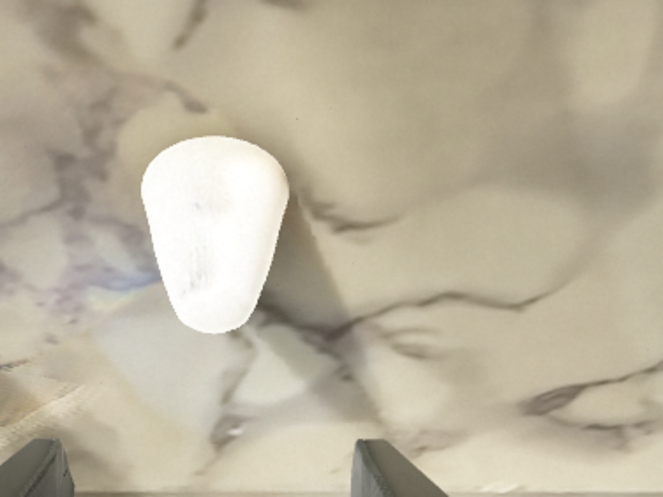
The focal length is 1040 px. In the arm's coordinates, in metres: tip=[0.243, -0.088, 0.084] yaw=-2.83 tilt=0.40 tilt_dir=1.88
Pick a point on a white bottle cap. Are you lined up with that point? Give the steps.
White bottle cap: pixel (228, 252)
Where the gripper would land: (213, 316)
Error right in the picture ≈ 0.002 m
Error up in the picture ≈ 0.016 m
Picture right, in the arm's axes = (cos(yaw), sin(yaw)) = (cos(-2.83), sin(-2.83)) = (-0.952, -0.307)
Picture up, in the arm's axes = (-sin(yaw), cos(yaw)) = (0.307, -0.952)
Move = error right · picture right + error up · picture up = 0.002 · (-0.952, -0.307) + 0.016 · (0.307, -0.952) = (0.003, -0.016) m
Target = tip + move = (0.243, -0.088) + (0.003, -0.016) = (0.246, -0.104) m
Distance to move = √(0.003² + (-0.016)²) = 0.016 m
Lined up (within 0.02 m)? 0.016 < 0.02, so yes
